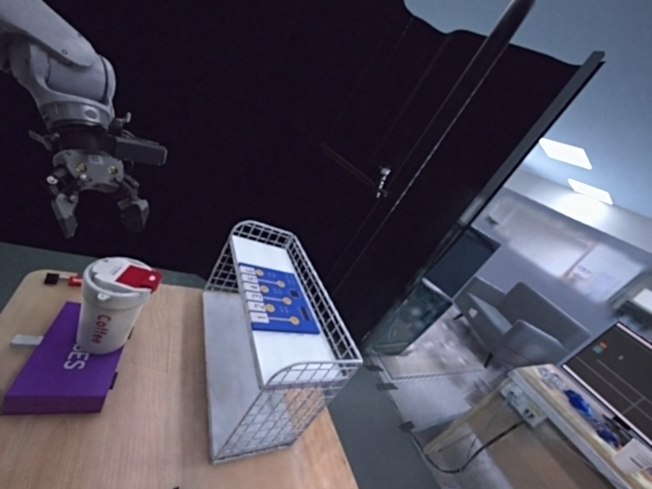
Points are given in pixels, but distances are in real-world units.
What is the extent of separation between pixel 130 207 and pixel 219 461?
44.1 cm

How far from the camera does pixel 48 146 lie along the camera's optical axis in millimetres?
395

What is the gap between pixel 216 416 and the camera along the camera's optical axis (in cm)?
47.9

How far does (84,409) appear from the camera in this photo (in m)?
0.400

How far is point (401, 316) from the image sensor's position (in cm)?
192.5

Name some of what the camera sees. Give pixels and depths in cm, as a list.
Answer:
- tumbler cup (103, 328): 41.1 cm
- circuit board (288, 311): 51.4 cm
- purple case (54, 390): 37.4 cm

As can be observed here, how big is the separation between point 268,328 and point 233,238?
0.913 ft

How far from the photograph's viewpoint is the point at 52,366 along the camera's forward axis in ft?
1.295

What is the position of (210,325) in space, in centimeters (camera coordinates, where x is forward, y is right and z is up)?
(63.6, -27.5, -19.4)

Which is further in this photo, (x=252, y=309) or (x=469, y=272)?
(x=469, y=272)

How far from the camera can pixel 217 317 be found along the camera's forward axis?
0.666 meters

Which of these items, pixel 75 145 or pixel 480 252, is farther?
pixel 480 252

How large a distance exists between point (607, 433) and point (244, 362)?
142.7cm

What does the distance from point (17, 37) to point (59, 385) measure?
0.472 metres

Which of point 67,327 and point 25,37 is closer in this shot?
point 25,37

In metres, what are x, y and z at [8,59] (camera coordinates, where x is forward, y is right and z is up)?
(0.374, -0.446, 0.261)

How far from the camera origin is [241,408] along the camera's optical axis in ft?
1.684

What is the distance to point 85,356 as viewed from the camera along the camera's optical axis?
42.6 cm
